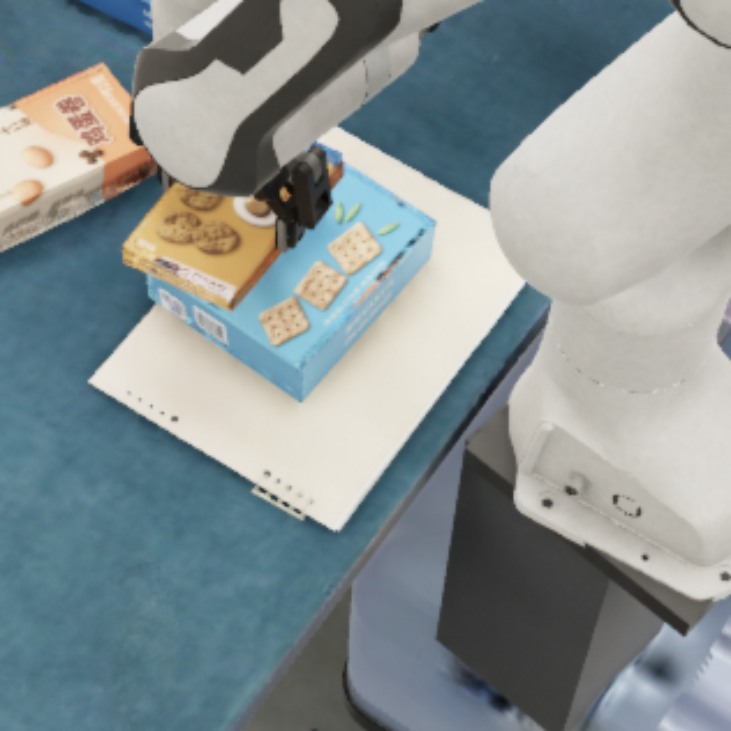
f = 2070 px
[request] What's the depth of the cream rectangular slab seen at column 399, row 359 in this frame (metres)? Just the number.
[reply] 1.51
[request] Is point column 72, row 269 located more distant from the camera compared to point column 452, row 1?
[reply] yes
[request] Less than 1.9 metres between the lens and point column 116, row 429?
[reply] yes
